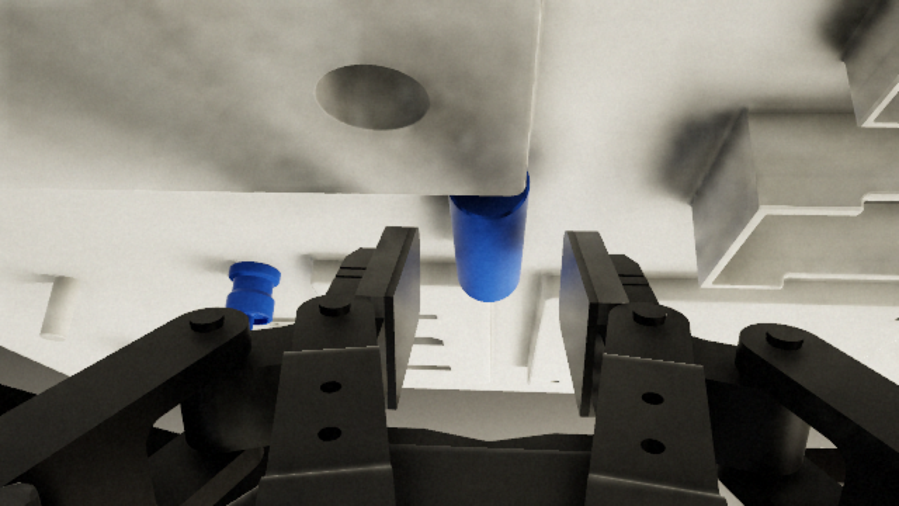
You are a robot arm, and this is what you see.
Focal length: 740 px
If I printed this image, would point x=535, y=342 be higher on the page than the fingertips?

No.

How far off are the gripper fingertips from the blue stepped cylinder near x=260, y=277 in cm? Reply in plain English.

Straight-line range from the fingertips to the blue stepped cylinder near x=260, y=277: 8.6 centimeters.

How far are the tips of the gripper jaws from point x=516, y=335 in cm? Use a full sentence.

From the fingertips, the distance to point x=516, y=335 comes to 11.9 centimeters.

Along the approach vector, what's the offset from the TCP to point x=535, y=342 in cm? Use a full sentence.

Measured along the approach axis, the fingertips are short of point x=535, y=342 by 8.0 centimeters.

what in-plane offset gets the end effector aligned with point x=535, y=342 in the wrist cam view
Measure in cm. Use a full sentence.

Getting the TCP in line with point x=535, y=342 takes 1.6 centimeters right and 5.8 centimeters down.

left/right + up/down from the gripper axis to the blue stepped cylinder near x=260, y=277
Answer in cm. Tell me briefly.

The gripper should go 6.5 centimeters left and 2.3 centimeters down.

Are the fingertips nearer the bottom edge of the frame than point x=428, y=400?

No.

